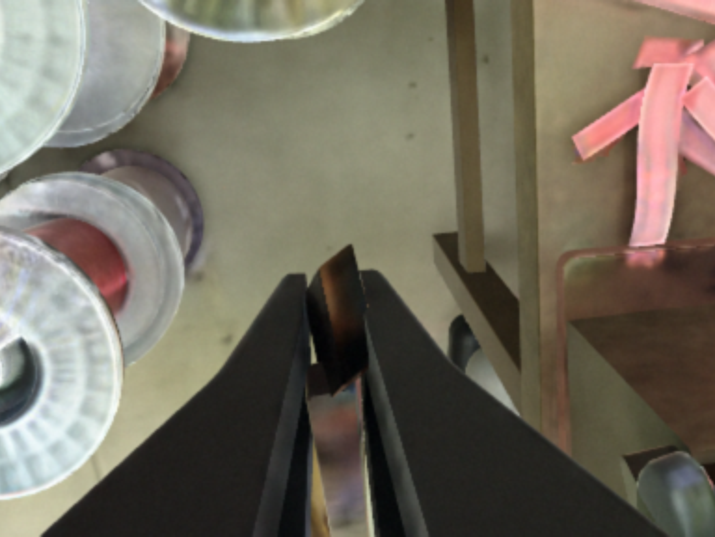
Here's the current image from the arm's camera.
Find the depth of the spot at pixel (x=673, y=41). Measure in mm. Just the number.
292
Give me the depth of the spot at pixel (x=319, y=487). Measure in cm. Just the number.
17.9
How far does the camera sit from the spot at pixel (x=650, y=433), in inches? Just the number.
9.4
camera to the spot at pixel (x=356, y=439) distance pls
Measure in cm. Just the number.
10.4
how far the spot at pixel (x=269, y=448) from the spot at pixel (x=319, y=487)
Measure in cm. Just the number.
12.1
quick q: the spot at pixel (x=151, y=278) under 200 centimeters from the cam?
yep
